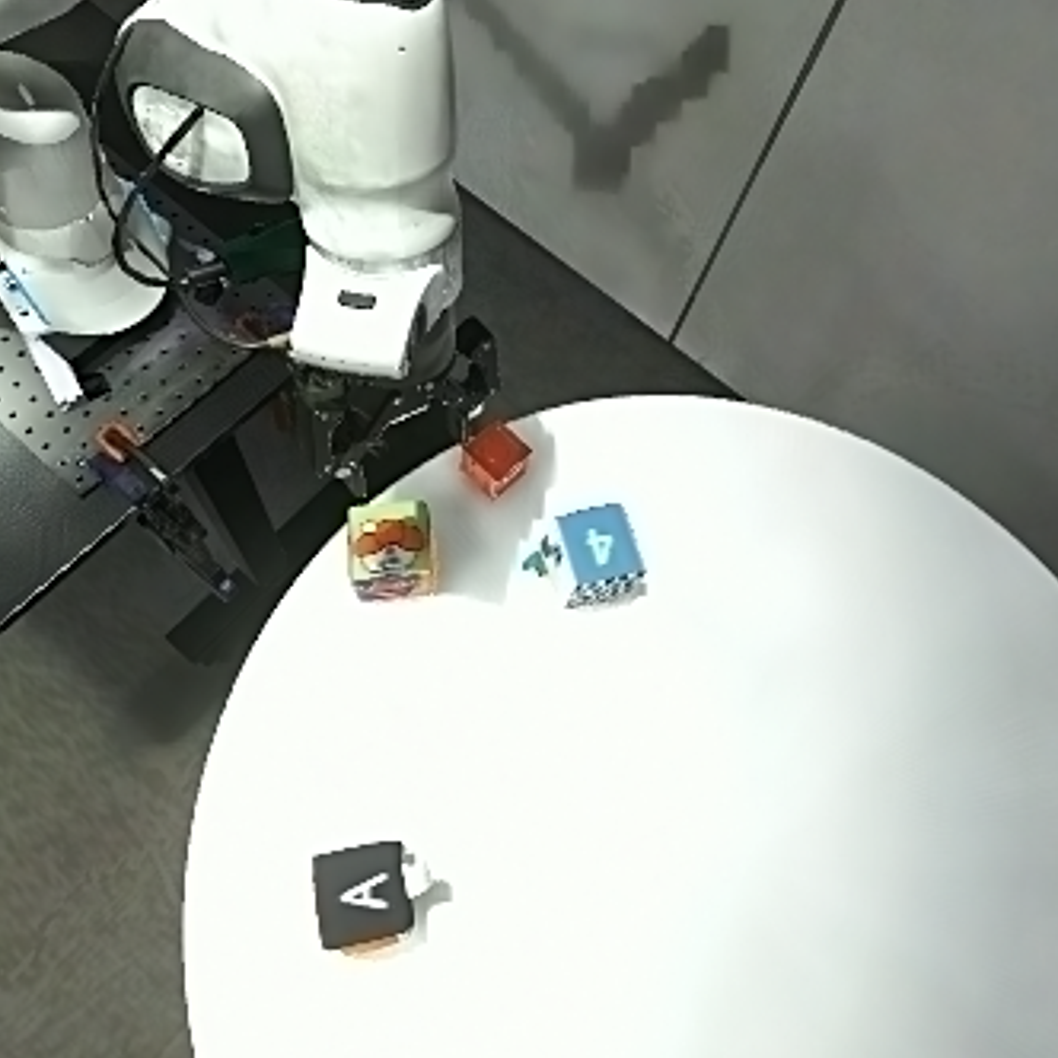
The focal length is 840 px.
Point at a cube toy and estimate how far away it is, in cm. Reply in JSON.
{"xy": [355, 919], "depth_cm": 68.5}
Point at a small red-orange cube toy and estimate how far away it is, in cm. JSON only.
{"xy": [511, 457], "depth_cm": 88.2}
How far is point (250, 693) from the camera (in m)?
0.822
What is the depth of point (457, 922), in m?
0.763
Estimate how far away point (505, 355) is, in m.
1.833
